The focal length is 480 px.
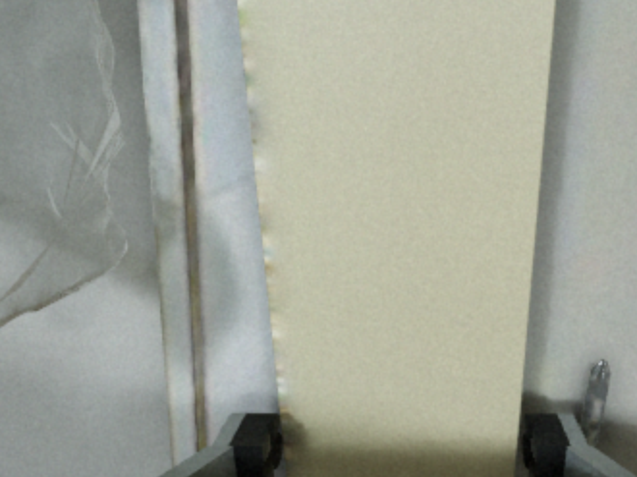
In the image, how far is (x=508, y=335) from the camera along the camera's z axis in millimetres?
125

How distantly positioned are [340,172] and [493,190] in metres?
0.040

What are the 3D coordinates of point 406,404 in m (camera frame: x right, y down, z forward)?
(0.029, 0.051, 0.143)

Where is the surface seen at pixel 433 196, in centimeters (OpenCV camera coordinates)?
(3.1, -1.1, 12.1)

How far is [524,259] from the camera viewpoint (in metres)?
0.117

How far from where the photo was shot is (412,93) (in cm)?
11.5

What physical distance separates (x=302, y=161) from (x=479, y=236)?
0.051 metres

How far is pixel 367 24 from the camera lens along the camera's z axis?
0.115 meters

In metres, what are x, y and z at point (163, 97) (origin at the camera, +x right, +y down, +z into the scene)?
(-0.042, -0.041, 0.154)

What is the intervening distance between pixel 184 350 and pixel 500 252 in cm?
11.7

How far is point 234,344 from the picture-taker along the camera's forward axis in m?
0.173

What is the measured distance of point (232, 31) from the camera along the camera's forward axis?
141mm

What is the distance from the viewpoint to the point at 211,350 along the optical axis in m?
0.177

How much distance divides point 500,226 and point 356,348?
5.6 centimetres

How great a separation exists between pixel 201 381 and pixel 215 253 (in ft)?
0.179

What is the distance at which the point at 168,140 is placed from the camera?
15.8 centimetres

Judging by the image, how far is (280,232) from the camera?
139mm

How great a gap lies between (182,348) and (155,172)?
62 millimetres
